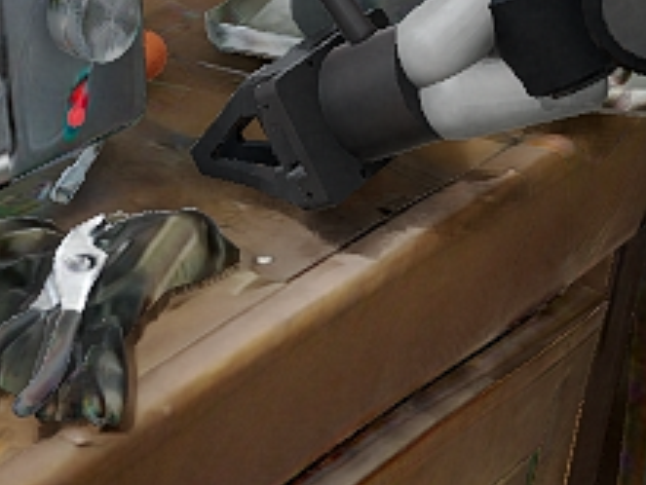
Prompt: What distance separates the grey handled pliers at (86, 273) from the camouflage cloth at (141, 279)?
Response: About 2.5 centimeters.

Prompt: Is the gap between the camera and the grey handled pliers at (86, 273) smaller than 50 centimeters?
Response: no

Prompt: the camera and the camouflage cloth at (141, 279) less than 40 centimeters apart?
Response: no

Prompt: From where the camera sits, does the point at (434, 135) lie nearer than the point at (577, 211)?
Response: yes

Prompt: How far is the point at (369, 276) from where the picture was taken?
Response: Depth: 81.5 centimeters.

